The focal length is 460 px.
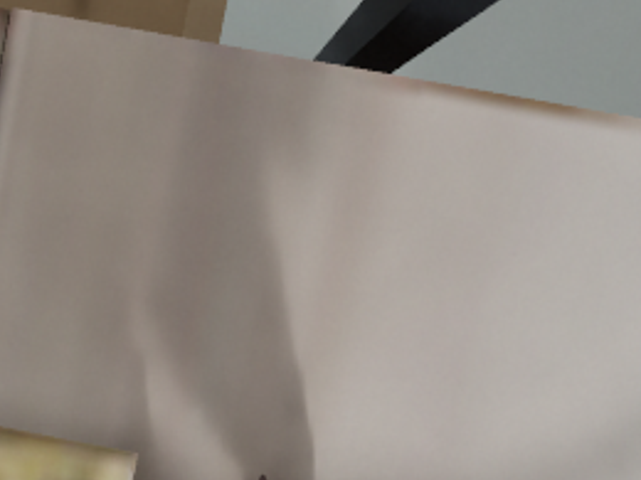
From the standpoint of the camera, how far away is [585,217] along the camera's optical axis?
87mm

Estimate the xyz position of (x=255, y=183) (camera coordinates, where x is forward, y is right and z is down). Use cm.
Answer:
(7.1, -1.2, -0.9)

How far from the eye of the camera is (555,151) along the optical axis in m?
0.09

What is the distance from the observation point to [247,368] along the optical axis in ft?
0.24

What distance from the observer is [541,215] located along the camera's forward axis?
0.09 m

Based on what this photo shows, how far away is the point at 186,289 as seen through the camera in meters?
0.07

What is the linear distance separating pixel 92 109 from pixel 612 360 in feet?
0.30

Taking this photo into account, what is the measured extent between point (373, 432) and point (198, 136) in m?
0.05

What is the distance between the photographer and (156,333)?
67 mm

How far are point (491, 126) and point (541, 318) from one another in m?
0.03

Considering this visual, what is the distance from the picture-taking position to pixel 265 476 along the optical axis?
7.2 centimetres

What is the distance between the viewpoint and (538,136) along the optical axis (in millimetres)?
84

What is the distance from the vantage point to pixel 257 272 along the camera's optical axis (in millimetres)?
72

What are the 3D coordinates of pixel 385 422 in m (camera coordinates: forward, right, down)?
(0.080, 0.007, 0.028)

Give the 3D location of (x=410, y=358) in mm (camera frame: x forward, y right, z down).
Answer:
(80, 11, 18)
